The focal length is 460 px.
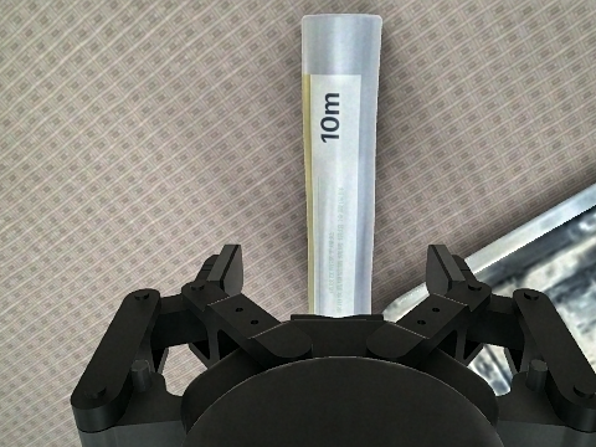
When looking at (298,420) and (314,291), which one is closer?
(298,420)

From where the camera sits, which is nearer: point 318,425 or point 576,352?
point 318,425

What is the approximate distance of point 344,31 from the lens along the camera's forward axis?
198mm

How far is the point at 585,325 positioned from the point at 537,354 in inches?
7.48

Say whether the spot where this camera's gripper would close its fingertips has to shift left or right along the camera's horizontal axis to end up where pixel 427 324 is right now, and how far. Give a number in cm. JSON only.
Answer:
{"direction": "right", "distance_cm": 2.1}

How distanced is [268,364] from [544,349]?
0.261ft

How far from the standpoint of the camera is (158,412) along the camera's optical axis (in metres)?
0.12

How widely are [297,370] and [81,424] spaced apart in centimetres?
6.4

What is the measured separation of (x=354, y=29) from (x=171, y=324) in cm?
14.3

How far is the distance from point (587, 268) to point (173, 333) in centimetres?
24.1

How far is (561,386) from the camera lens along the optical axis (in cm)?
11.5

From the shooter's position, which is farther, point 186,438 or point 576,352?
point 576,352

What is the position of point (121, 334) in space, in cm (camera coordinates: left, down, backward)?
(5.4, 3.4, -14.4)

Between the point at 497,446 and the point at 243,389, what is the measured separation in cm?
5.0

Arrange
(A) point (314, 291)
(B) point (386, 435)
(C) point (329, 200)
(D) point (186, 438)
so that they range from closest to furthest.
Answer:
(B) point (386, 435)
(D) point (186, 438)
(C) point (329, 200)
(A) point (314, 291)

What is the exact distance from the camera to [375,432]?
0.07 m

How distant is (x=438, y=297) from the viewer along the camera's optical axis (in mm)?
148

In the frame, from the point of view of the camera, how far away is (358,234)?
0.23 m

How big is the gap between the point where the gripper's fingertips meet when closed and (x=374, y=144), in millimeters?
60

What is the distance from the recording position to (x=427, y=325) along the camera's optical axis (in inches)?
5.25

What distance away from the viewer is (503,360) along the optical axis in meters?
0.29

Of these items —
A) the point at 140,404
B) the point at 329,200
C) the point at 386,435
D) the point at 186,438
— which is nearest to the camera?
the point at 386,435

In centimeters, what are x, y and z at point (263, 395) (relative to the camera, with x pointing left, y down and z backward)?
(0.6, 3.2, -8.5)

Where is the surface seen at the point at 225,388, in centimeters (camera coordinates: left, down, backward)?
(1.9, 4.3, -12.1)

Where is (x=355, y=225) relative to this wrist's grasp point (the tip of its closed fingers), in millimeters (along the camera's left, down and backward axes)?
(-12, -15, -15)

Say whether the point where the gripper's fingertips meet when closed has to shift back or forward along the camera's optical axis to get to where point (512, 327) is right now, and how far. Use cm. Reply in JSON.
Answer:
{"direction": "back", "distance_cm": 6.1}

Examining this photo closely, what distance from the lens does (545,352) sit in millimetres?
128
